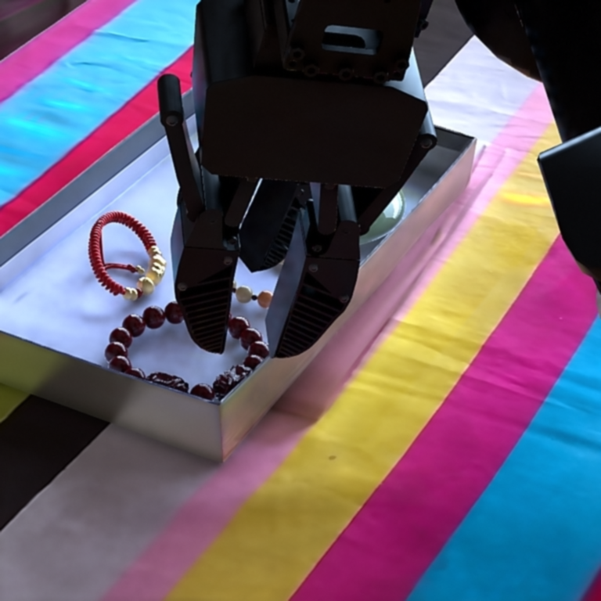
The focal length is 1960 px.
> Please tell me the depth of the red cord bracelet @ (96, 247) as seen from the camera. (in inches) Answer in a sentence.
Its depth is about 41.2 in.
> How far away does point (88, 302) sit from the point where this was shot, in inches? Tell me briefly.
About 41.2 in from the camera.
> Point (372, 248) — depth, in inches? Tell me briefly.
43.2 in, roughly.
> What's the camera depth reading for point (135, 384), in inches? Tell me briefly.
Around 36.9 in.
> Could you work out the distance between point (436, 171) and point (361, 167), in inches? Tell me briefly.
Roughly 17.6 in.
